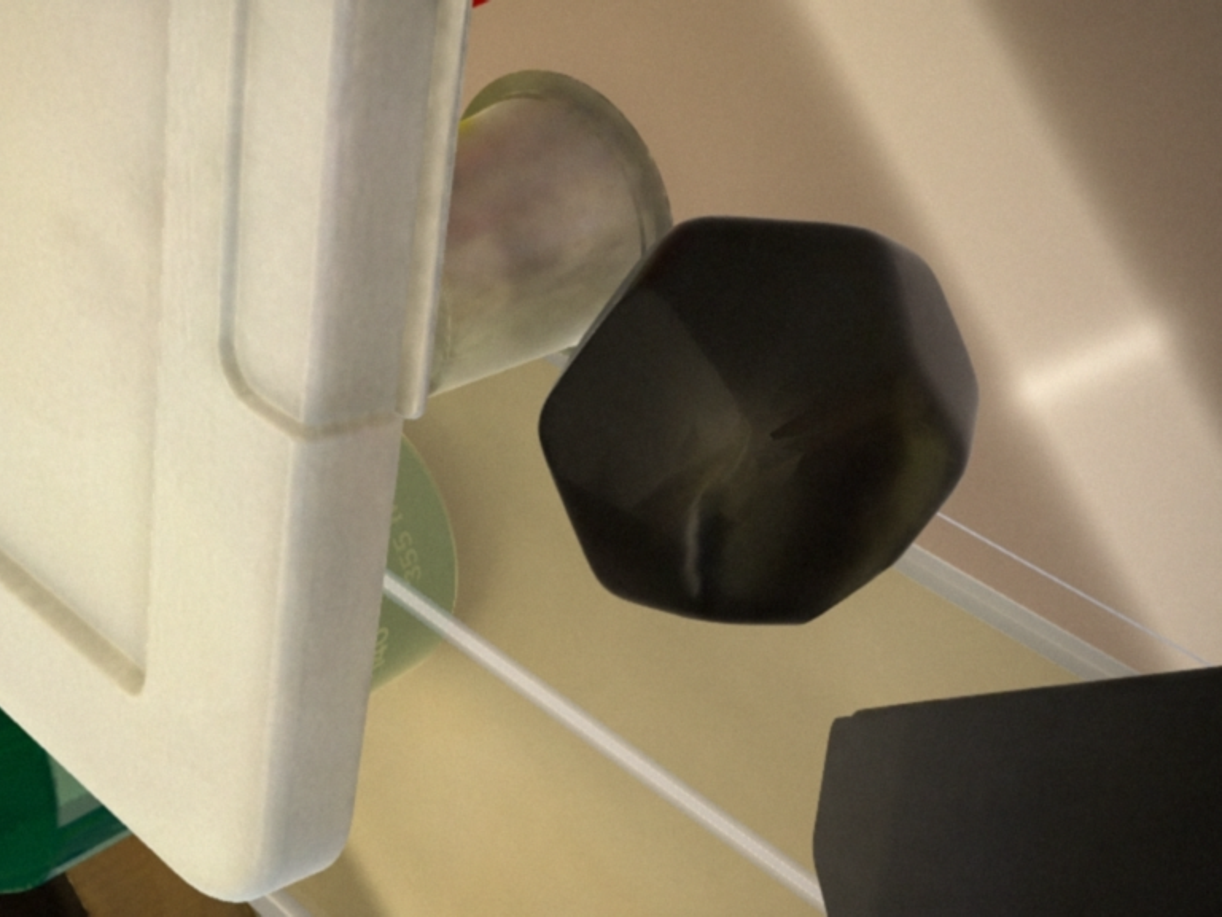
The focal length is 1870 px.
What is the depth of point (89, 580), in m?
0.223
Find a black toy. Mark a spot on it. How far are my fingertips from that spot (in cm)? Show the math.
Where the fingertips would meet: at (348, 777), depth ≈ 11.9 cm
Black toy: at (680, 435), depth ≈ 24.9 cm
Ahead = object depth - fingertip depth = 24.9 - 11.9 = 13.0 cm
Right of the fingertips ≈ 4.0 cm
Down from the fingertips ≈ -2.3 cm
Total distance = sqrt(ahead^2 + right^2 + down^2) = sqrt(13.0^2 + 4.0^2 + (-2.3)^2) = 13.8 cm
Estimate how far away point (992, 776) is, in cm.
8.7
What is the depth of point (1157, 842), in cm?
7.0
